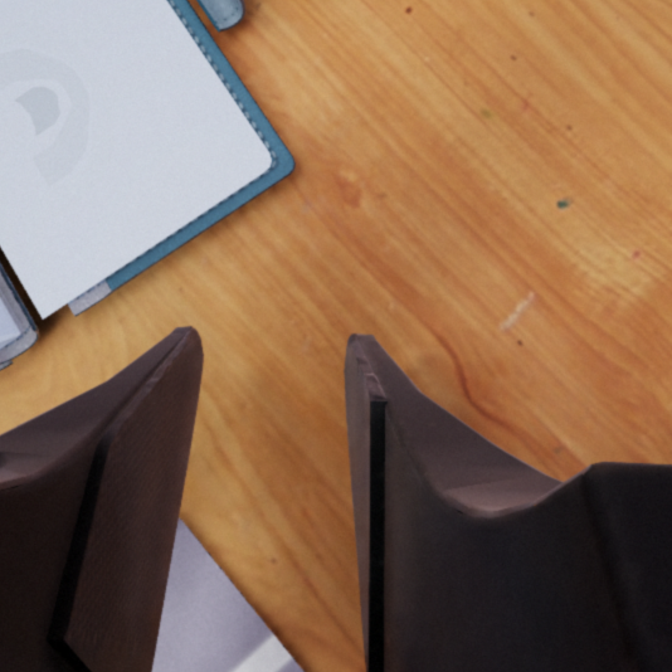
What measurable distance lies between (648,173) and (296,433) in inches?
4.17

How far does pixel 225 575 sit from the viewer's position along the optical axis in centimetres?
17.4

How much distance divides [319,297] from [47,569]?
0.11 meters

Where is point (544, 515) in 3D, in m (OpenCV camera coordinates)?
(0.012, 0.010, 0.041)

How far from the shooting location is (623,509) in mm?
35

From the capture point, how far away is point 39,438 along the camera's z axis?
8.5 cm

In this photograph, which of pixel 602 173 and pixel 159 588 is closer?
pixel 159 588

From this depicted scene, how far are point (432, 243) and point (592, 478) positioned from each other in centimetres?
14.6

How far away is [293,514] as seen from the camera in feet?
0.58

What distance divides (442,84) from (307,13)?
0.132ft

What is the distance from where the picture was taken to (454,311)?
17.7cm

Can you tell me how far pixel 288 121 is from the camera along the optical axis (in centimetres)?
18.3

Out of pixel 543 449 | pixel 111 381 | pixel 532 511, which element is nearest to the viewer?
pixel 532 511

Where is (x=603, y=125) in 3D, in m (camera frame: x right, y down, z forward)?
(0.065, -0.052, 0.177)

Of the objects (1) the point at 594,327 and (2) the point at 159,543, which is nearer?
(2) the point at 159,543

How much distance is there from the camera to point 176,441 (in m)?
0.13

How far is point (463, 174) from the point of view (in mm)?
179
